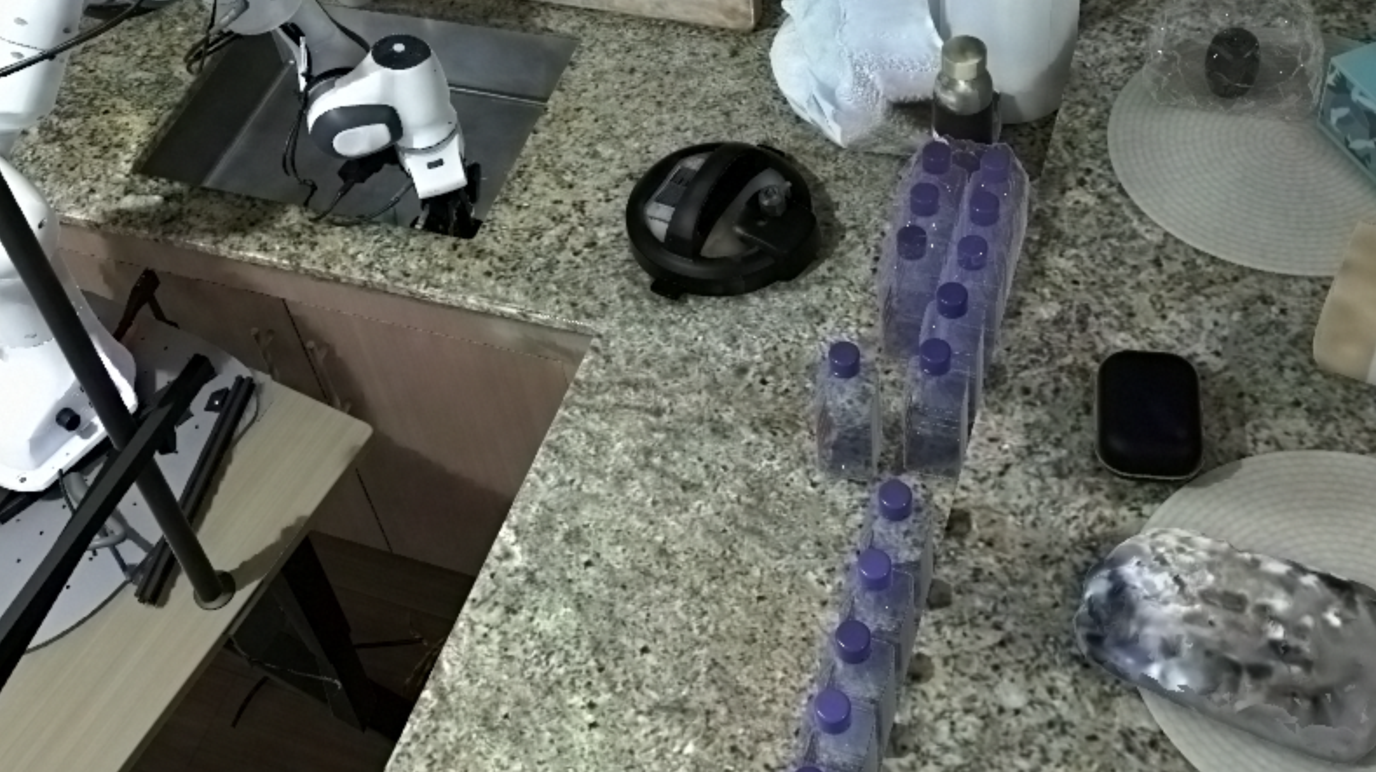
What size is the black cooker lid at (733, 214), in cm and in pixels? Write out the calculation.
Real size ≈ 22.7 cm
Endpoints: (628, 245), (810, 193)
Size in the image = √((810 - 628)² + (245 - 193)²) = 189 px
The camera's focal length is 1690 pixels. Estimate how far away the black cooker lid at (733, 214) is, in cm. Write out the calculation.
Depth = focal length · real size / size in the image = 1690 · 22.7 / 189 = 203.0 cm
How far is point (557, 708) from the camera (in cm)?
165.7
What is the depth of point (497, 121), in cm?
248.8
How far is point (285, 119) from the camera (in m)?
2.572
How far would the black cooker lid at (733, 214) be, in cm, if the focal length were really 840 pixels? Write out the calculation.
Depth = focal length · real size / size in the image = 840 · 22.7 / 189 = 100.9 cm
